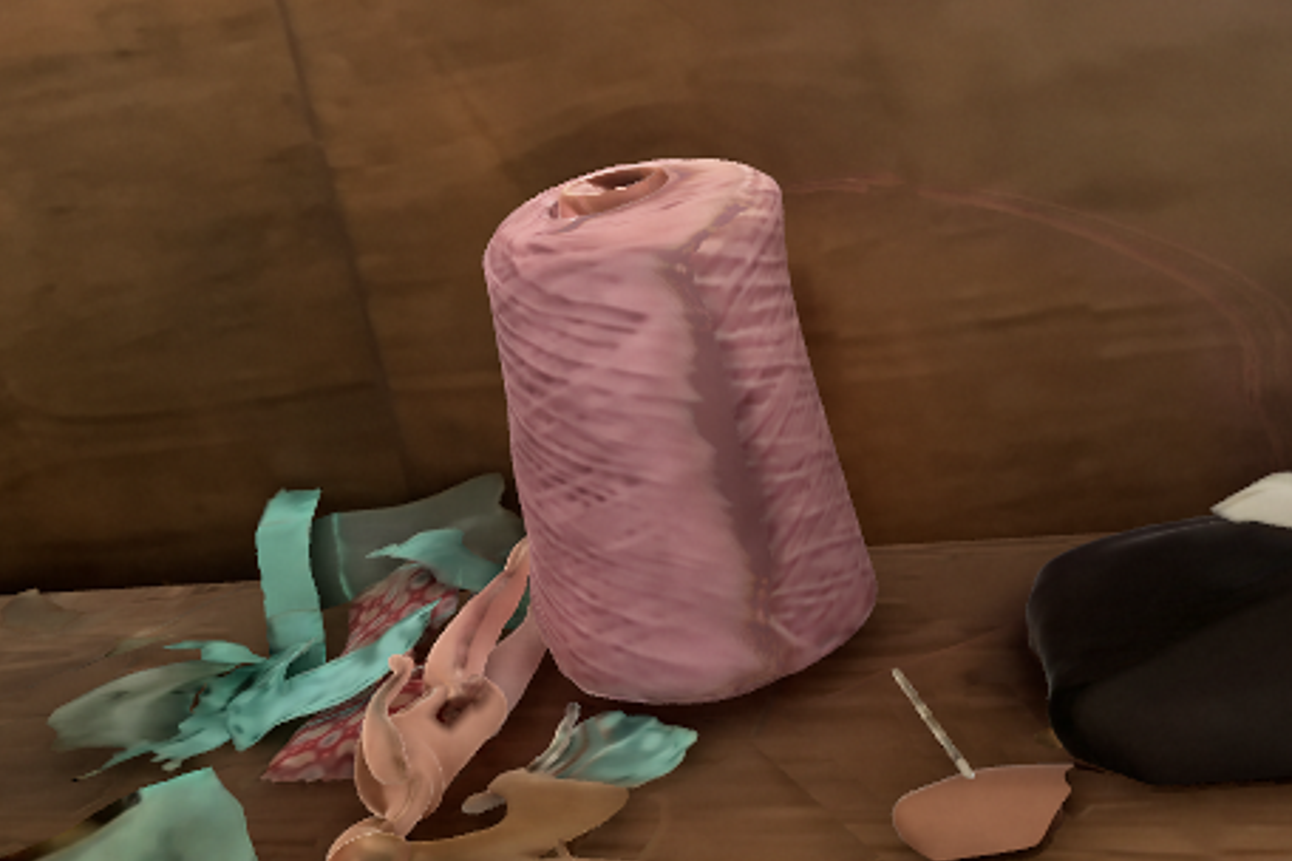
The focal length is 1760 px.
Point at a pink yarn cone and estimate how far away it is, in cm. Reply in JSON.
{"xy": [610, 414], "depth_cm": 59.4}
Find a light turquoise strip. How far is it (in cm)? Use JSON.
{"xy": [287, 528], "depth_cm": 78.6}
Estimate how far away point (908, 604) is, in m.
0.676
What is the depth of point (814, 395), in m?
0.631
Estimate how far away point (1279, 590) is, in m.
0.557
